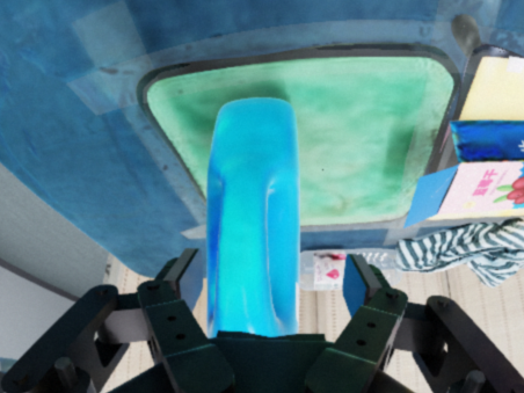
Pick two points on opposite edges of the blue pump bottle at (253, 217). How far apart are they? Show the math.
Physical span ≈ 6.8 cm
Edges: (206, 217), (300, 217)
Span in pixels = 300 - 206 = 94 px
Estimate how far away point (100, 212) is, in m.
0.446
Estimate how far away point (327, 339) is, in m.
0.821
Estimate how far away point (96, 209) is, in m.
0.437
